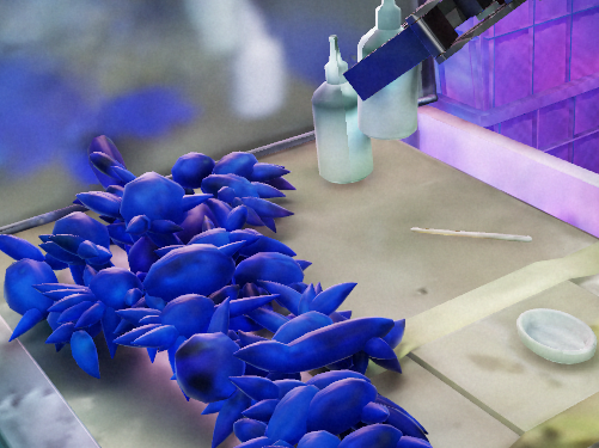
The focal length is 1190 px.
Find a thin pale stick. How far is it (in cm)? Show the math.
Location: (426, 231)
Endpoints: (411, 229), (531, 239)
Apparent size = √((531 - 411)² + (239 - 229)²) = 120 px
Physical size ≈ 7.5 cm
Depth = focal length × physical size / apparent size = 1190 × 7.5 / 120 = 74.4 cm
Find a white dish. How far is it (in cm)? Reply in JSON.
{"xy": [558, 326], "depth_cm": 60.8}
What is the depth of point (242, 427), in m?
0.502
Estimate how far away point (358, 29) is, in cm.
86.4
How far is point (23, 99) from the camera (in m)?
0.740
